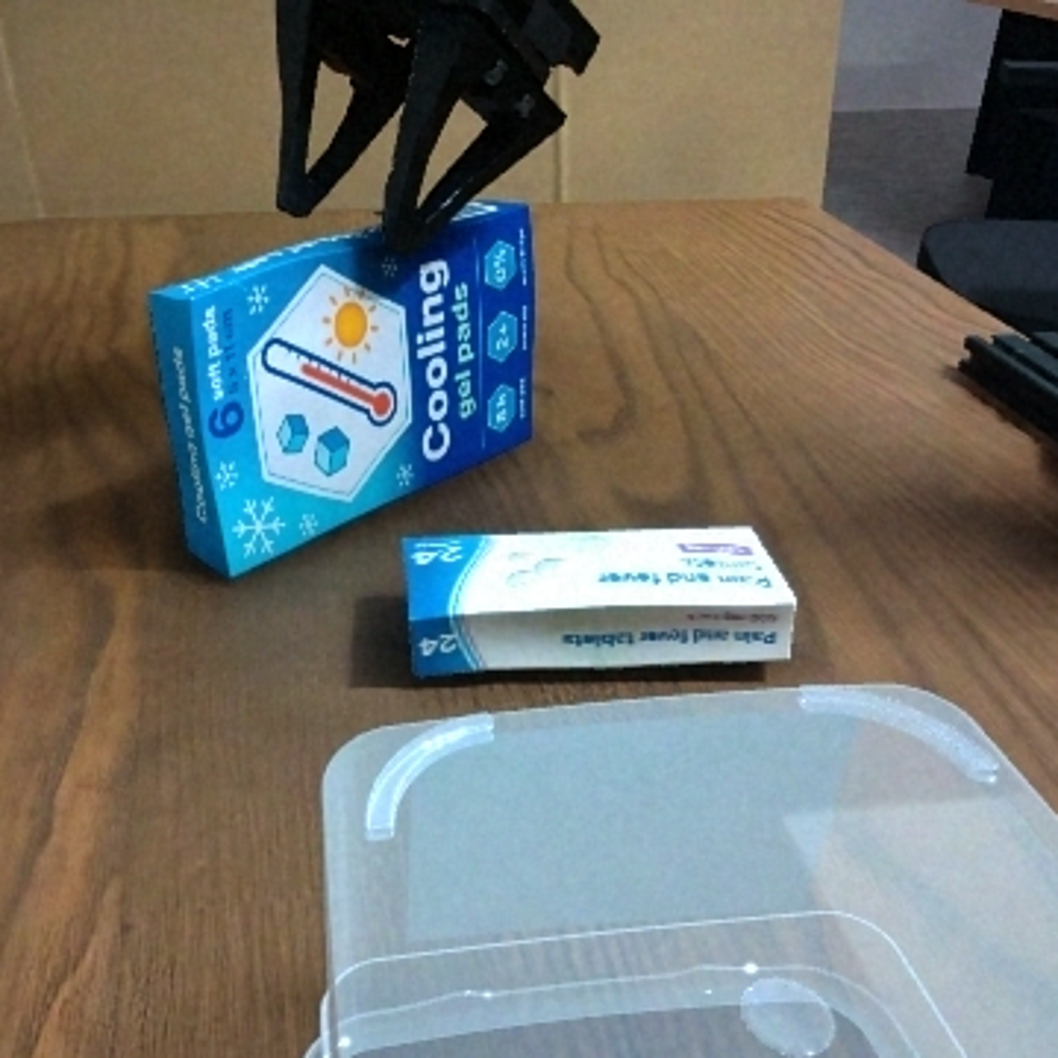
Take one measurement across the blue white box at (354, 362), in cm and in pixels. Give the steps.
Physical span ~ 10.7 cm
Opposite edges: (323, 238), (389, 502)
Apparent span = sqrt((389 - 323)**2 + (502 - 238)**2) = 272 px
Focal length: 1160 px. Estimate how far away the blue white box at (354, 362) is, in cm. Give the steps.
Depth = focal length * physical span / apparent span = 1160 * 10.7 / 272 = 45.6 cm
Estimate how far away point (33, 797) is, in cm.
32.5
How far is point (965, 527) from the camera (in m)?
0.45
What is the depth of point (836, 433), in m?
0.53
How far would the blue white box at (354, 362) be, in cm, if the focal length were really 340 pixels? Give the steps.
Depth = focal length * physical span / apparent span = 340 * 10.7 / 272 = 13.4 cm
